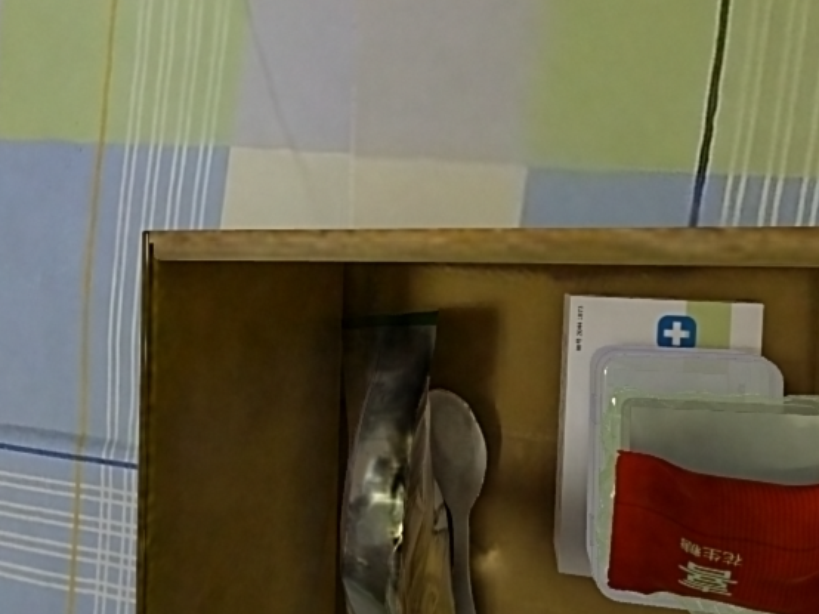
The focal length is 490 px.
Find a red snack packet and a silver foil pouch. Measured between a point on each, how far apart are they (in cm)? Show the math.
Red snack packet: at (784, 534), depth ≈ 12.3 cm
Silver foil pouch: at (374, 543), depth ≈ 16.5 cm
Gap across the image ≈ 11.1 cm
Depth gap = 16.5 - 12.3 = 4.2 cm
Distance = √(gap across the image² + depth gap²) = √(11.1² + 4.2²) = 11.9 cm
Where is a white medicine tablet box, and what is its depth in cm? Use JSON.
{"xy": [581, 338], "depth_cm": 19.4}
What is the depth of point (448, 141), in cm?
23.0
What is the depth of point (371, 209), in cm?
23.7
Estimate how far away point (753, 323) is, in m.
0.183
